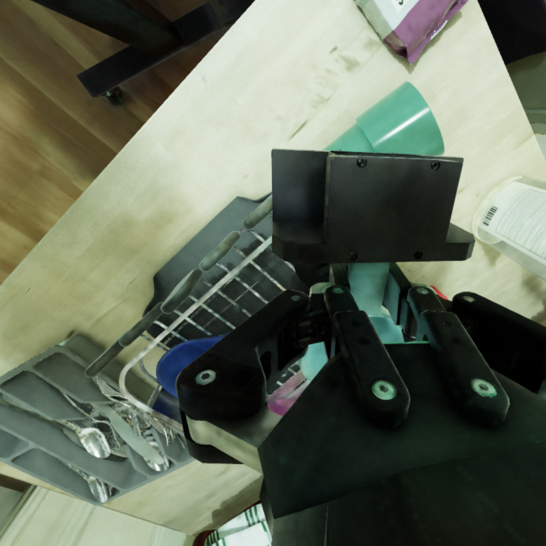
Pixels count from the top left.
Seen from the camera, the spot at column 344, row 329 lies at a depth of 0.09 metres.
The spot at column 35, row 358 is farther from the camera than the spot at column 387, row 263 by 0.32 metres.
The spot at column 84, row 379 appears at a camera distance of 0.52 metres.
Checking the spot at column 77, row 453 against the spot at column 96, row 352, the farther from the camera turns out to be the spot at column 77, row 453.
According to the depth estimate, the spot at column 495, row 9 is 0.58 metres from the camera.
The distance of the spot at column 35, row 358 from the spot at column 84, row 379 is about 0.08 metres.
